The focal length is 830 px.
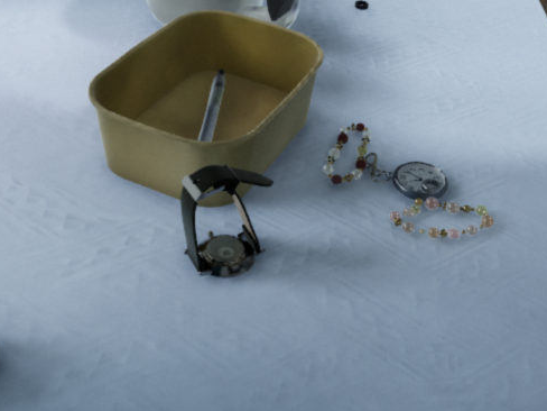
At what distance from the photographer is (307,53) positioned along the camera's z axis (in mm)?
634

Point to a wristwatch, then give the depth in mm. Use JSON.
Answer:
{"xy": [213, 262], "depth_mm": 510}

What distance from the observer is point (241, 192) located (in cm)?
56.3

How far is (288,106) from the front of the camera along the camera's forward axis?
57.6cm

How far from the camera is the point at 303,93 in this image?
1.964ft

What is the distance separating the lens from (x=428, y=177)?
0.593 metres

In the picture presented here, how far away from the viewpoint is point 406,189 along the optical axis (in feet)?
1.894

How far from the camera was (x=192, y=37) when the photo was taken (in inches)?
25.83

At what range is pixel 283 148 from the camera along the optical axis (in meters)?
0.610
